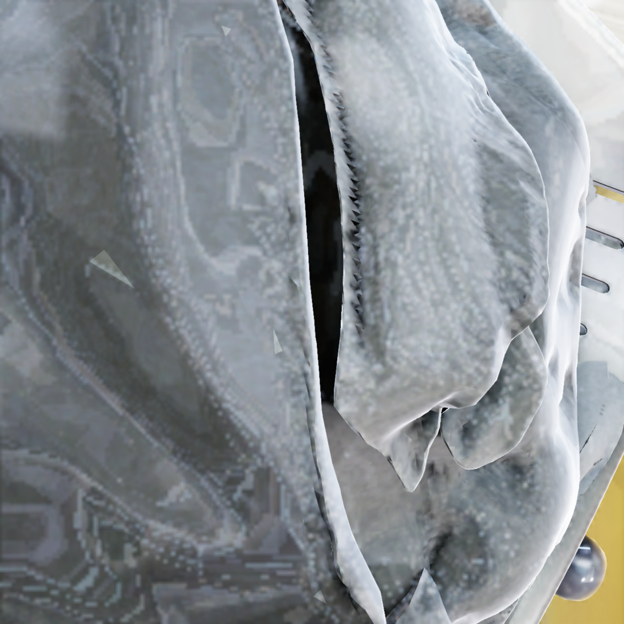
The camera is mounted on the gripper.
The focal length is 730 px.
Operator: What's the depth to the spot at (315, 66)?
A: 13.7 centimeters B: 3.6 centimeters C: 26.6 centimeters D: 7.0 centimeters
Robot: C
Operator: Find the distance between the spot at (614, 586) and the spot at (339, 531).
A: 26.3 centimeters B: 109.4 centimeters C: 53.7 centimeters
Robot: C
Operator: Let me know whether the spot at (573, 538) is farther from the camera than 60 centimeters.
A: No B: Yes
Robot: A
